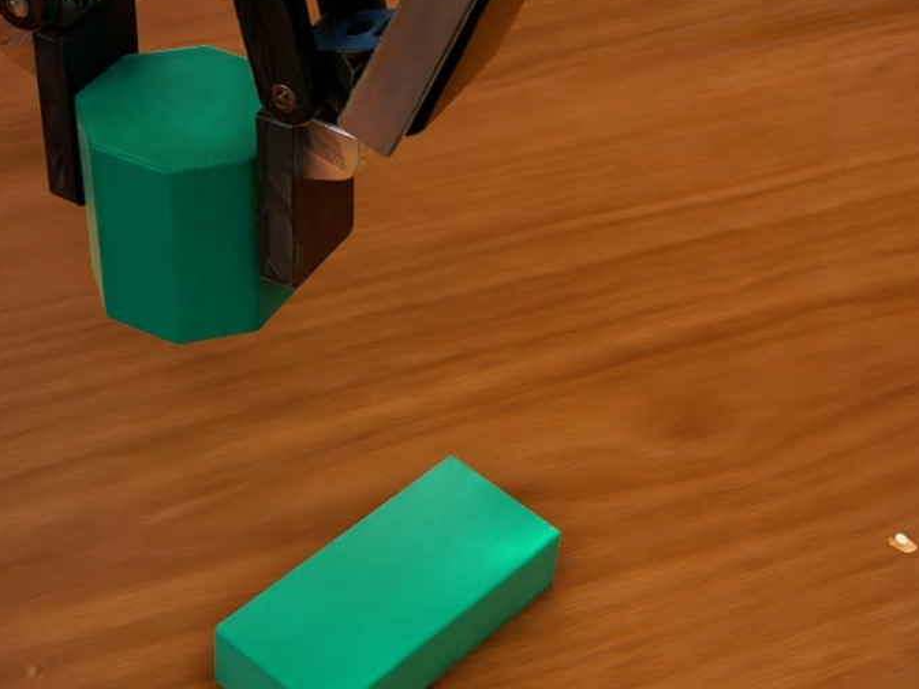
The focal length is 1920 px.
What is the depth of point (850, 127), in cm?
49.0
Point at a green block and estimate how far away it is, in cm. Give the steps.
Position in the image: (429, 580)
Opposite edges: (337, 537), (439, 677)
Span in pixels = sqrt((439 - 337)^2 + (677 - 537)^2) = 173 px
Real span: about 3.1 cm
Distance from the camera = focal length * real span / span in pixels = 1920 * 3.1 / 173 = 34.4 cm
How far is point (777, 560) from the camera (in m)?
0.37
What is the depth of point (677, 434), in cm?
39.7
